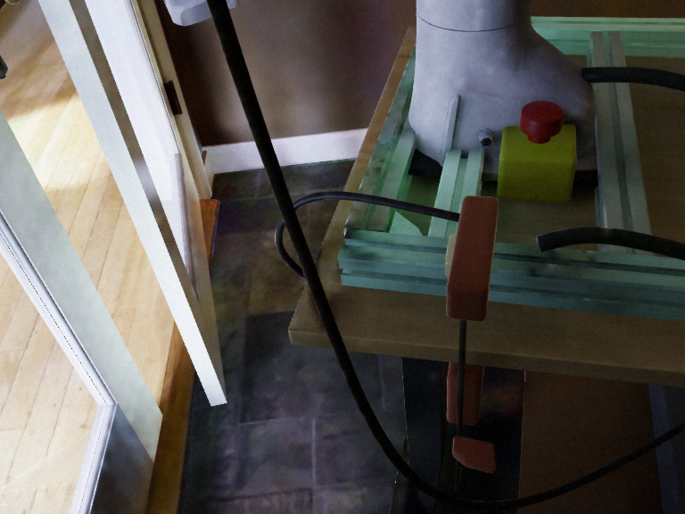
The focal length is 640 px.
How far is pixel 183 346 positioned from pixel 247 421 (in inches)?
9.93

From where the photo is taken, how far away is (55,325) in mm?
953

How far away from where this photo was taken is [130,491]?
3.687ft

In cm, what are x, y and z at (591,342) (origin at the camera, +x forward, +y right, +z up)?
(49.9, 19.9, -6.8)

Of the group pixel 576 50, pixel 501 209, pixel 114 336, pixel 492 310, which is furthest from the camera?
pixel 114 336

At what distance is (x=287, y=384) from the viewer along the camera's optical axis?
141.1cm

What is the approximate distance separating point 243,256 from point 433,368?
0.91 meters

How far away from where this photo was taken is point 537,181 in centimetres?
59.6

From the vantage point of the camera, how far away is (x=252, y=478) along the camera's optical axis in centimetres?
125.6

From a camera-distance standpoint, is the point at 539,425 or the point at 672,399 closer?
the point at 672,399

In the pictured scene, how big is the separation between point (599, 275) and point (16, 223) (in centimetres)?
72.2

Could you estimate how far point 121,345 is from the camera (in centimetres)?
115.2

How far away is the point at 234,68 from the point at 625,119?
59.6 centimetres

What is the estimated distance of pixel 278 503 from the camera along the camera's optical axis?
3.979ft

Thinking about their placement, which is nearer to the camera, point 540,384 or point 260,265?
point 540,384

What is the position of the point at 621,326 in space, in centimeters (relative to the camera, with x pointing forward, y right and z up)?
(50.7, 22.6, -5.6)

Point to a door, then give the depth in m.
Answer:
(130,131), 0.968 m

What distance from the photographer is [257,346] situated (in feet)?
4.92
